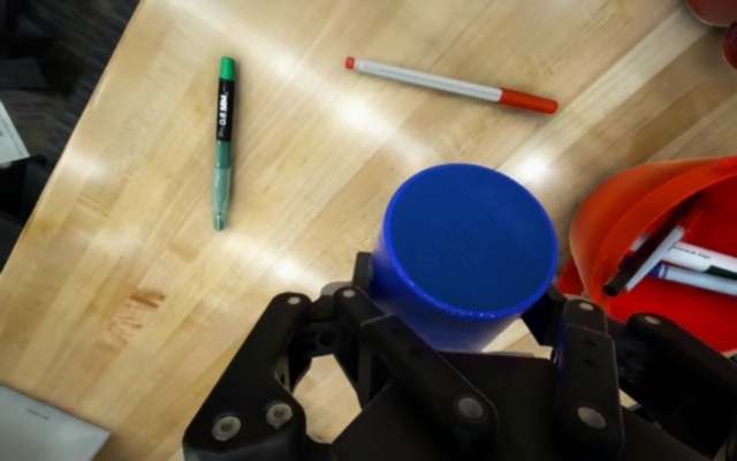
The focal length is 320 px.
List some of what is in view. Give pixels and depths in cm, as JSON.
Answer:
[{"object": "red-capped marker", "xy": [487, 93], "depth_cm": 22.1}, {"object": "white marker", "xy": [676, 273], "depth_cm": 23.4}, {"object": "green pen", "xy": [228, 80], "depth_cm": 22.1}, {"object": "black pen", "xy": [648, 250], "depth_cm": 19.9}]

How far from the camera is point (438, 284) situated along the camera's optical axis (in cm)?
10.6

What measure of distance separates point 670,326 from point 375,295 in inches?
4.00

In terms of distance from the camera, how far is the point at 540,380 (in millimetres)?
83

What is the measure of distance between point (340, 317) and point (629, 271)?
17.8cm

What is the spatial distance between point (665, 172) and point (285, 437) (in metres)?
0.25

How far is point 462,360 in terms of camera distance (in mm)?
89

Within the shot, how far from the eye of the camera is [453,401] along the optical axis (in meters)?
0.07

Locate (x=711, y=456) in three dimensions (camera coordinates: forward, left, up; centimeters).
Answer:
(8.4, -8.9, -5.9)

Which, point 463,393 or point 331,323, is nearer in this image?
point 463,393

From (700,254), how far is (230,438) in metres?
0.31

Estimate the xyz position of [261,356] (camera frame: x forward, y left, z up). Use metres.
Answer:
(0.084, 0.028, -0.033)

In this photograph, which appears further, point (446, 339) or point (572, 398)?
point (446, 339)

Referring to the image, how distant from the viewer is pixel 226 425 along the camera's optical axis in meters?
0.07

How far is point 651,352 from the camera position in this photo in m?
0.10

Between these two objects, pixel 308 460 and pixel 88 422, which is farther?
pixel 88 422

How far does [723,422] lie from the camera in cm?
9.1

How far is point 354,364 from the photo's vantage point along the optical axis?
0.370ft
